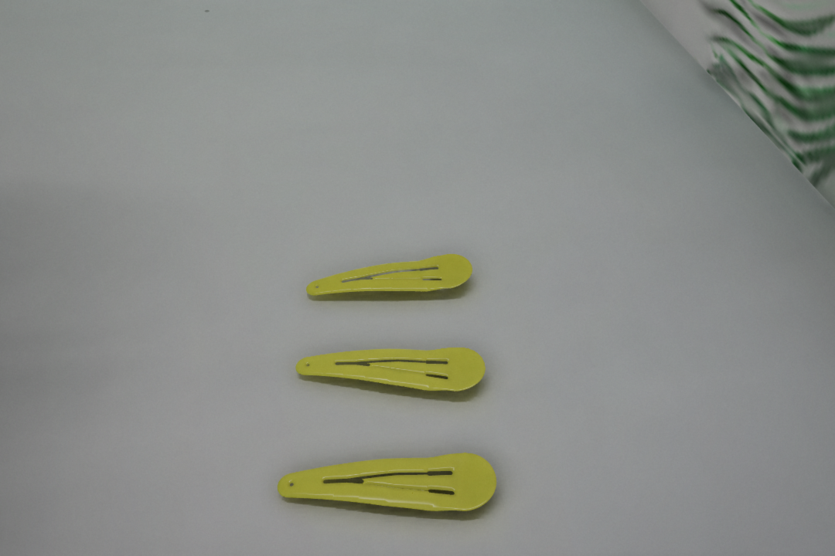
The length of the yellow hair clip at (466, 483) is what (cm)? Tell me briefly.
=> My estimate is 4.5 cm.
